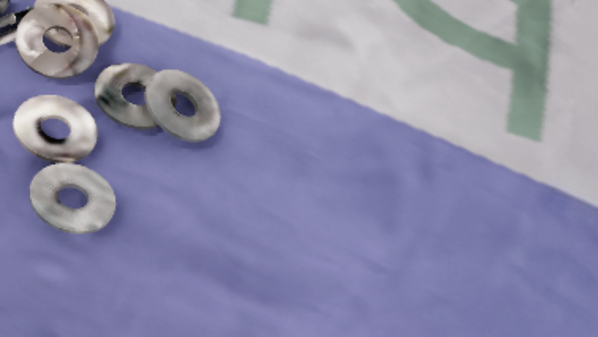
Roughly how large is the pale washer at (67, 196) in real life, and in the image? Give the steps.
Real size: about 1.7 cm
Edge pixels: (33, 179), (111, 218)
Size in the image = sqrt((111 - 33)^2 + (218 - 179)^2) = 87 px
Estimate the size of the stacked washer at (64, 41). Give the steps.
Real size: about 1.7 cm
Edge pixels: (16, 41), (99, 41)
Size in the image = 99 - 16 = 83 px
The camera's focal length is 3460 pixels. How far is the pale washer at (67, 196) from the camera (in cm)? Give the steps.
Depth = focal length * real size / size in the image = 3460 * 1.7 / 87 = 67.6 cm
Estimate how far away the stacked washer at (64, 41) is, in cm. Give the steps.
Depth = focal length * real size / size in the image = 3460 * 1.7 / 83 = 70.9 cm
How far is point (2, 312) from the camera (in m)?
0.640
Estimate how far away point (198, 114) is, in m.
0.681
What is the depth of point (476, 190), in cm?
69.3
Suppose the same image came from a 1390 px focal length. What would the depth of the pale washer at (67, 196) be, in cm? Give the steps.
Depth = focal length * real size / size in the image = 1390 * 1.7 / 87 = 27.2 cm
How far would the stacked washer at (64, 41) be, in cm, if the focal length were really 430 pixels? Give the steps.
Depth = focal length * real size / size in the image = 430 * 1.7 / 83 = 8.8 cm
